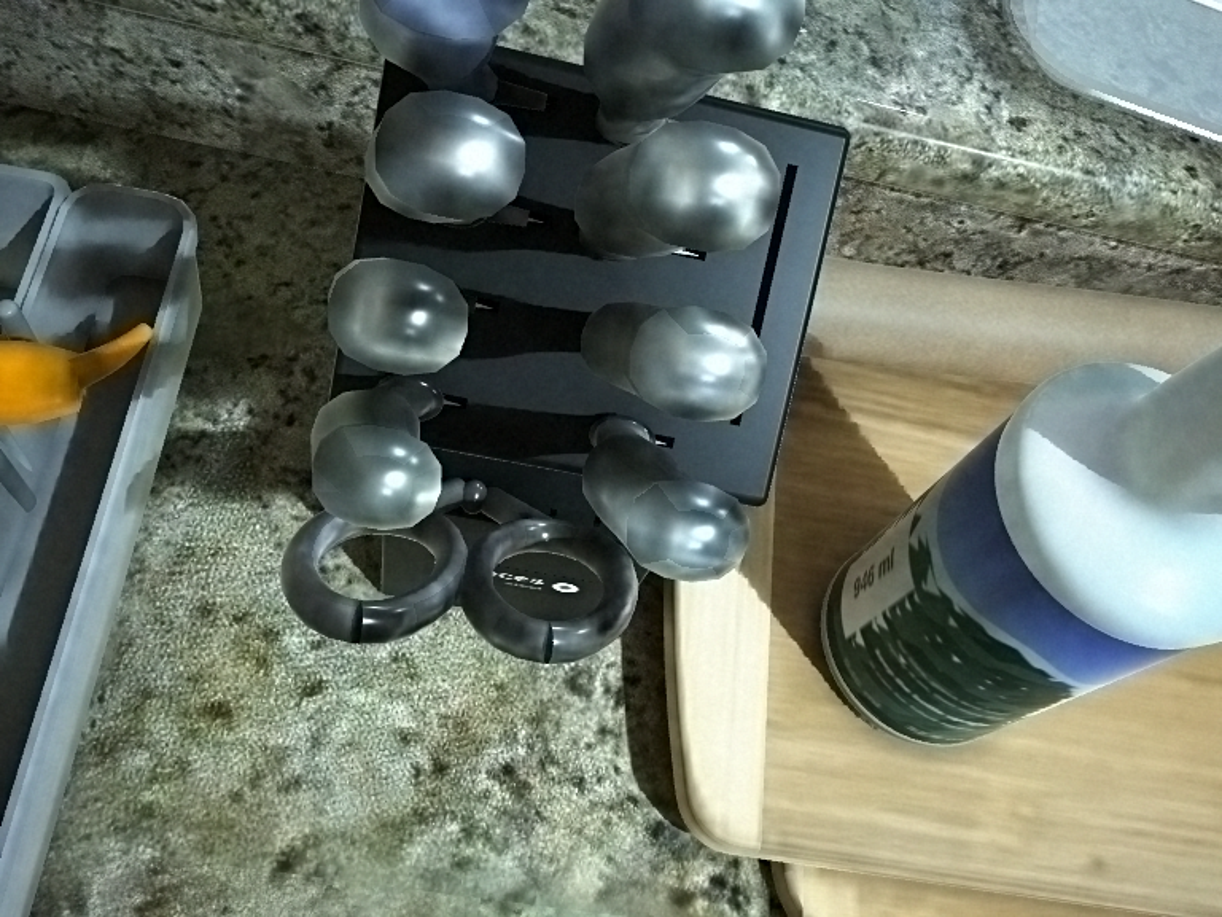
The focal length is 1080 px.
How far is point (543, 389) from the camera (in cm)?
30.1
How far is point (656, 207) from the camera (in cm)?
17.8
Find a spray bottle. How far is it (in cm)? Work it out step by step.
Pixel: (955, 604)
Endpoints: (994, 430), (1098, 687)
Size in the image = √((1098 − 994)² + (687 − 430)²) = 277 px
Real size ≈ 8.6 cm
Depth = focal length × real size ÷ size in the image = 1080 × 8.6 ÷ 277 = 33.5 cm
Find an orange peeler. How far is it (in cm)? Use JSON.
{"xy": [45, 390], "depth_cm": 33.4}
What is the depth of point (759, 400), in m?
0.308
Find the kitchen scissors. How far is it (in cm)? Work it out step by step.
Pixel: (443, 586)
Endpoints: (286, 548), (637, 585)
Size in the image = √((637 − 286)² + (585 − 548)²) = 353 px
Real size ≈ 8.7 cm
Depth = focal length × real size ÷ size in the image = 1080 × 8.7 ÷ 353 = 26.6 cm
